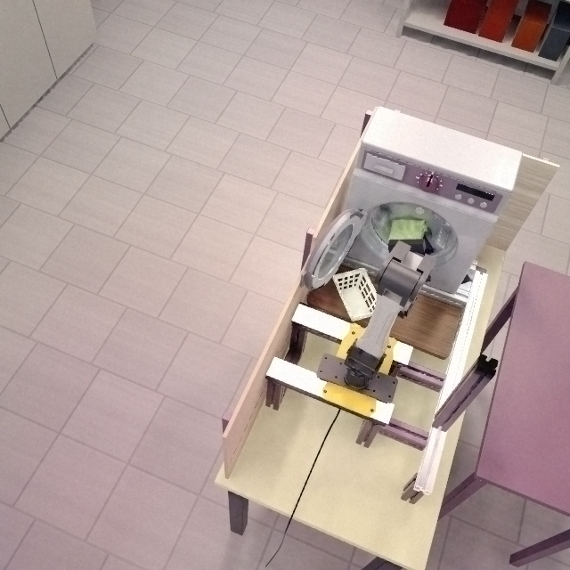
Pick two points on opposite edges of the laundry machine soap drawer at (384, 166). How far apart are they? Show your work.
True size ≈ 10.1 cm
Edge pixels: (365, 160), (404, 173)
Size in pixels = √((404 - 365)² + (173 - 160)²) = 41 px
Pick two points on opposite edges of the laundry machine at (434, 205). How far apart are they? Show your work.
True size ≈ 37.2 cm
Edge pixels: (351, 179), (494, 225)
Size in pixels = √((494 - 351)² + (225 - 179)²) = 150 px
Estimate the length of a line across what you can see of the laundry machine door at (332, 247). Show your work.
True size ≈ 24.0 cm
Edge pixels: (307, 289), (355, 209)
Size in pixels = √((355 - 307)² + (289 - 209)²) = 93 px
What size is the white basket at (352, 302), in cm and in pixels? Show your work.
True size ≈ 14.5 cm
Edge pixels: (348, 271), (368, 316)
Size in pixels = √((368 - 348)² + (316 - 271)²) = 49 px
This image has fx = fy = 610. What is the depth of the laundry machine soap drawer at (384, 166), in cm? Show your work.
Distance from the camera = focal length · true size / size in pixels = 610 · 10.1 / 41 = 150.3 cm
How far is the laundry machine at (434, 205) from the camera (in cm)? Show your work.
Distance from the camera = focal length · true size / size in pixels = 610 · 37.2 / 150 = 151.3 cm
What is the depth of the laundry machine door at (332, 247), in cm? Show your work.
Distance from the camera = focal length · true size / size in pixels = 610 · 24.0 / 93 = 157.4 cm
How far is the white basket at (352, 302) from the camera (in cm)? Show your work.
Distance from the camera = focal length · true size / size in pixels = 610 · 14.5 / 49 = 180.5 cm
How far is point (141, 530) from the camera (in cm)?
223.1
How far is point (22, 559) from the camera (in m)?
2.15
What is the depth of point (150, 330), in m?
2.67
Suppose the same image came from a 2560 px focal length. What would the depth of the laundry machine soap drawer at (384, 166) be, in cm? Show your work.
Distance from the camera = focal length · true size / size in pixels = 2560 · 10.1 / 41 = 630.6 cm
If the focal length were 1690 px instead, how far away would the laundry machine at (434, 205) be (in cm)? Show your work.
Distance from the camera = focal length · true size / size in pixels = 1690 · 37.2 / 150 = 419.1 cm
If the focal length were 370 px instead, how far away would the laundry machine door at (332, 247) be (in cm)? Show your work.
Distance from the camera = focal length · true size / size in pixels = 370 · 24.0 / 93 = 95.5 cm
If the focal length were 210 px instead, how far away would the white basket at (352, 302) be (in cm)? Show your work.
Distance from the camera = focal length · true size / size in pixels = 210 · 14.5 / 49 = 62.1 cm
